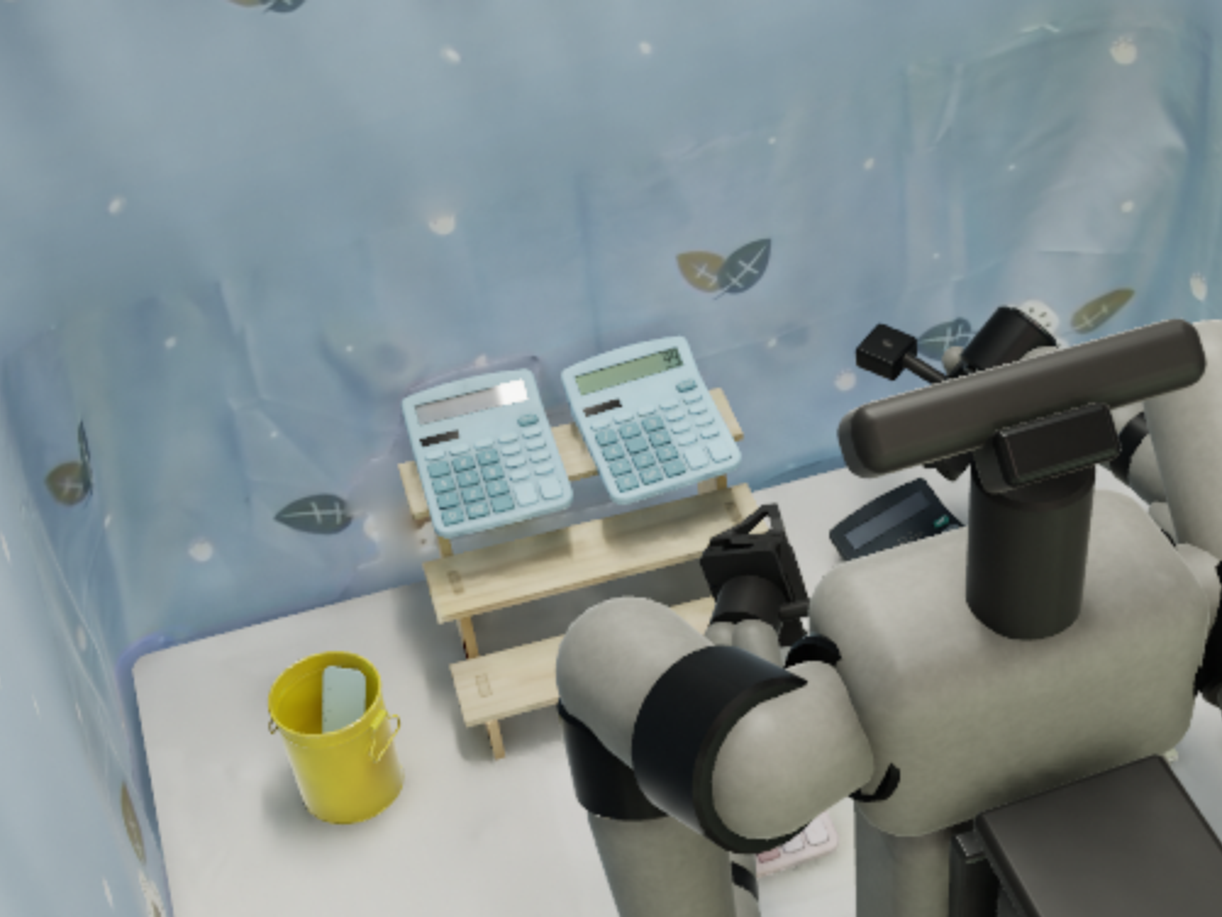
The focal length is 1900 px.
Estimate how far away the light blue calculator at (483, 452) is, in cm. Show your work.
Physical span ~ 12.0 cm
Opposite edges: (417, 470), (550, 434)
Apparent span = sqrt((550 - 417)**2 + (470 - 434)**2) = 138 px
Depth = focal length * physical span / apparent span = 1900 * 12.0 / 138 = 165.2 cm
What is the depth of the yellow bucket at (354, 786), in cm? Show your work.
Physical span ~ 14.9 cm
Opposite edges: (303, 658), (378, 814)
Apparent span = sqrt((378 - 303)**2 + (814 - 658)**2) = 173 px
Depth = focal length * physical span / apparent span = 1900 * 14.9 / 173 = 163.6 cm
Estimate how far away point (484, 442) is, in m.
1.661
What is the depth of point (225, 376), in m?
1.617
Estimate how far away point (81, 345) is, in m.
1.553
